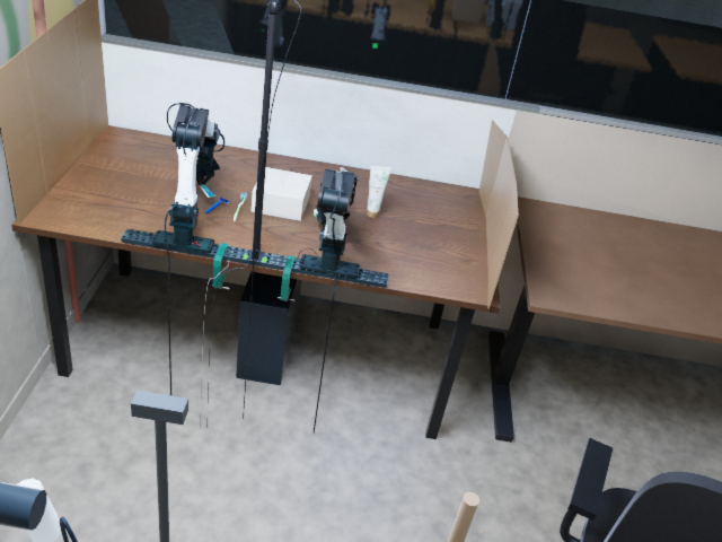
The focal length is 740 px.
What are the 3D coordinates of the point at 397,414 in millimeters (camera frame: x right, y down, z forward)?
(151, 593, 3034)

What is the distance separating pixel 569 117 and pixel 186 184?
1523 mm

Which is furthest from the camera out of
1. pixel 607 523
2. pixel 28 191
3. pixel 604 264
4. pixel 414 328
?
pixel 414 328

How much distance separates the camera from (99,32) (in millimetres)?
2883

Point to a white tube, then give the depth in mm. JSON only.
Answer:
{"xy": [375, 192], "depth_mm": 2765}

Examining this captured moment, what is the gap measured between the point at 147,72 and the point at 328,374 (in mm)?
1454

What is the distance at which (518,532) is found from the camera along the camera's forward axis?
8.724 feet

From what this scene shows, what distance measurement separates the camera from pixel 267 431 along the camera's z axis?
9.413 ft

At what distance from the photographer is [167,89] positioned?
3008 mm

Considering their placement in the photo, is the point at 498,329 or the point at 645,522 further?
the point at 498,329

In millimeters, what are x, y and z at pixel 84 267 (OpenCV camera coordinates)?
(-1207, -17, 3206)

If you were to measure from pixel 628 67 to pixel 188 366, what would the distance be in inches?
83.69

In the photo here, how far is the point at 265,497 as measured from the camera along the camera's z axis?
8.628 ft

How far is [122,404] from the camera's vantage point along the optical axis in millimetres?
2877

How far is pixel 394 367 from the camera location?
3257 millimetres

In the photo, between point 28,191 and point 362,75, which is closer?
point 28,191

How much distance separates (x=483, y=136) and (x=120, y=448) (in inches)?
73.11

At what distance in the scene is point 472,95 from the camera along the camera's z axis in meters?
2.922
